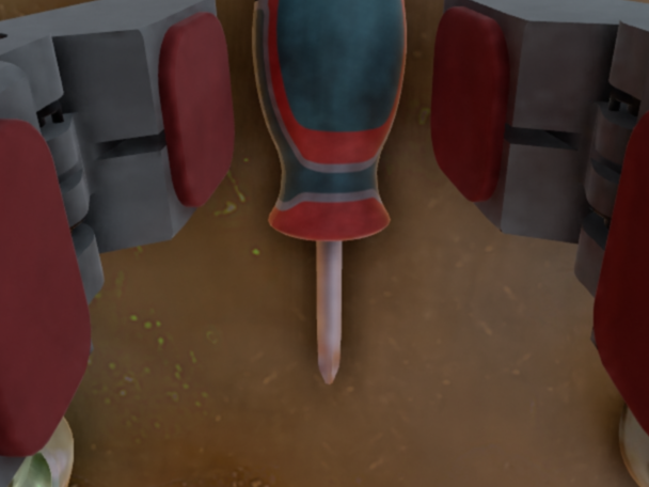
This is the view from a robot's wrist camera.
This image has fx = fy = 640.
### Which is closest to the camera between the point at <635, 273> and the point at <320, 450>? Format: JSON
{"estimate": "point at <635, 273>"}

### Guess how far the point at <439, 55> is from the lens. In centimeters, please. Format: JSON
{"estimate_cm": 12.2}

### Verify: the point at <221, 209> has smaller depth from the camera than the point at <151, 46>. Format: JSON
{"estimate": false}

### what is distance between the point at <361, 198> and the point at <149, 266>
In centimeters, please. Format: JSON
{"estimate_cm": 6.1}

